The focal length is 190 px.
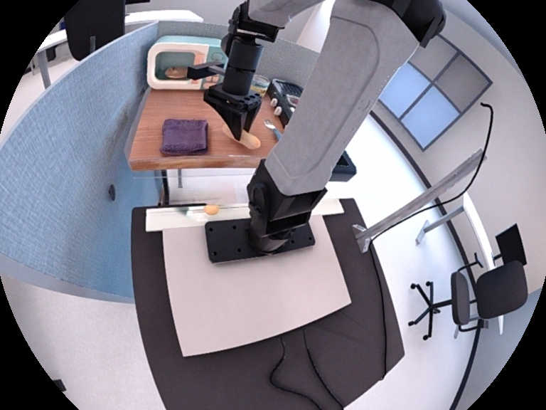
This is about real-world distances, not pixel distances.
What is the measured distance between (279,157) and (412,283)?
194.5cm

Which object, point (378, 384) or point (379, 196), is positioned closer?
point (378, 384)

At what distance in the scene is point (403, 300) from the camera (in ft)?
4.269

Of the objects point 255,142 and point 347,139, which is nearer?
point 347,139

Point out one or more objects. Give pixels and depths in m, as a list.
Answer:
- purple cloth (185, 141): 0.367 m
- yellow elongated food (248, 140): 0.400 m

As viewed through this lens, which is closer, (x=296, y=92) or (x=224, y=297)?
(x=224, y=297)

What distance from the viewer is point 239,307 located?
0.873ft

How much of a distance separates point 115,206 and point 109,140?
197mm

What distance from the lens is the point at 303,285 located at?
1.060 ft

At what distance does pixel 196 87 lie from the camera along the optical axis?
0.483 meters

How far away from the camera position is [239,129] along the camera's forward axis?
37.5cm

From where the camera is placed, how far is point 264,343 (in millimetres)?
257

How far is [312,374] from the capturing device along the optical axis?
9.74 inches

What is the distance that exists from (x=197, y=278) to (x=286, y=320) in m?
0.157

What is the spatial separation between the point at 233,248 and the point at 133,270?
171mm

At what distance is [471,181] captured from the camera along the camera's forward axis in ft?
0.627

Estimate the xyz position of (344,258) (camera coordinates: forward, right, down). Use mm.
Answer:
(397, 157, 118)

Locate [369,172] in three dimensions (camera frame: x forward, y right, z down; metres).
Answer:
(2.004, 1.095, -0.368)
